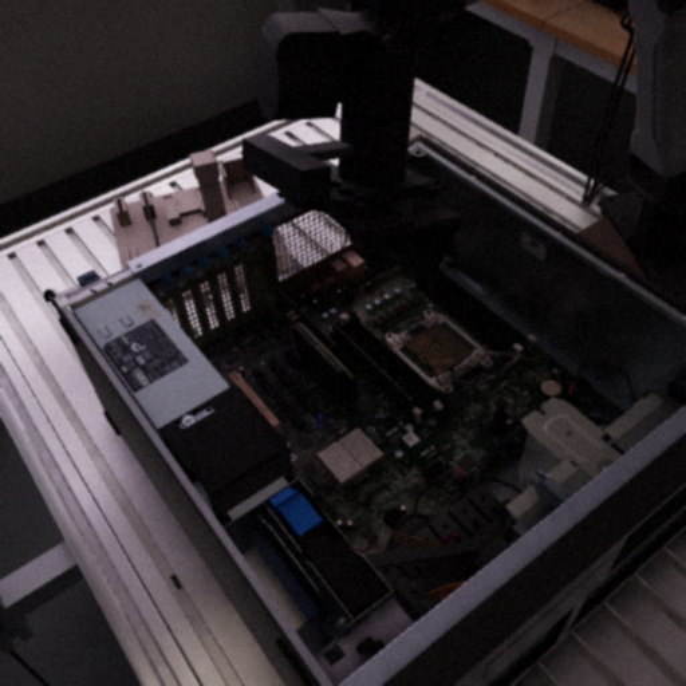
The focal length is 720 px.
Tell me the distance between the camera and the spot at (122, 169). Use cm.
approx. 235.9 cm
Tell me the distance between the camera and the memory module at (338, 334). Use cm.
approx. 76.6 cm
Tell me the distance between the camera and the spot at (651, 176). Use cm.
approx. 77.4 cm
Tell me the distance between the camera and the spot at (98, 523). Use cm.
approx. 68.3 cm
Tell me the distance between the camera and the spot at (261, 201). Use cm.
approx. 71.5 cm
